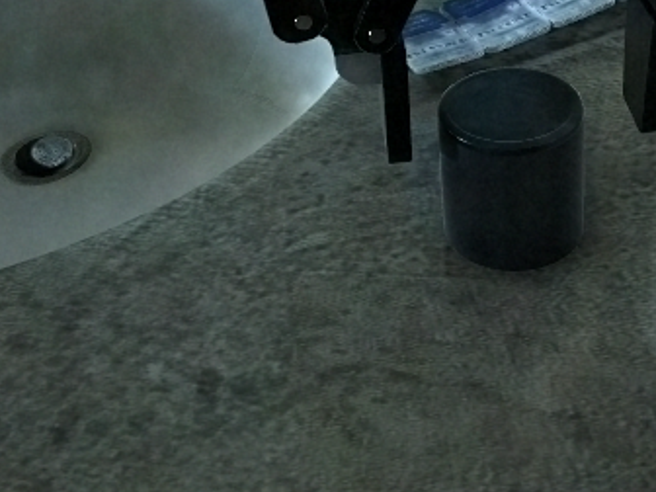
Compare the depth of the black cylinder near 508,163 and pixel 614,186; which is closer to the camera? the black cylinder near 508,163
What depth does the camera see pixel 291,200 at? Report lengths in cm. approximately 34.2 cm
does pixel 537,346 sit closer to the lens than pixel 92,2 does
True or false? true
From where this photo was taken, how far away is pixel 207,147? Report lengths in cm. approximately 61.1 cm
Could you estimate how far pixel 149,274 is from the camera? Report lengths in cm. approximately 32.2 cm
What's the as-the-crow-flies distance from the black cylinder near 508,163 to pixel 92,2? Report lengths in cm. approximately 42.4 cm
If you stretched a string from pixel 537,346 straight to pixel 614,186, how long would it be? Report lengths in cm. approximately 7.5 cm
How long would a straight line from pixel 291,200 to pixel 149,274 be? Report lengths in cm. approximately 5.5 cm
